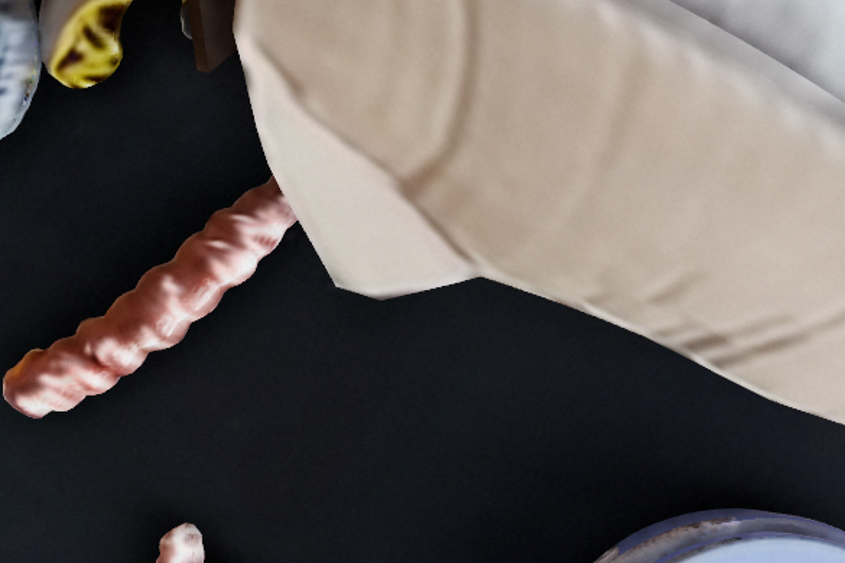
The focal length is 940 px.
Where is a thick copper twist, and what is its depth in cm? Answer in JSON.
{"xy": [94, 348], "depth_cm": 27.0}
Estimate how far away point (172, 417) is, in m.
0.290
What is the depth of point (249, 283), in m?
0.294
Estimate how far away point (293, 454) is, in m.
0.288
